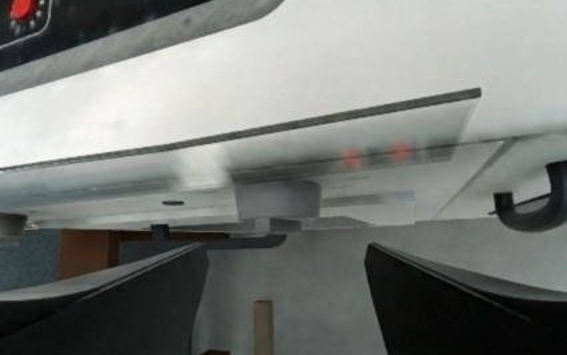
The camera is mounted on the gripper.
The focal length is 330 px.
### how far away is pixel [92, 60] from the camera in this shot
12.5 cm

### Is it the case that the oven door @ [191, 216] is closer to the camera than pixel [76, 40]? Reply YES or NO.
NO

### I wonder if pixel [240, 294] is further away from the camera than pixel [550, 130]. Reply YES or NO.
YES

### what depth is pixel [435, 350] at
6.7 cm

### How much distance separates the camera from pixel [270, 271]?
64.8 cm

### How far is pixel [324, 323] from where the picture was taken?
59.3 cm

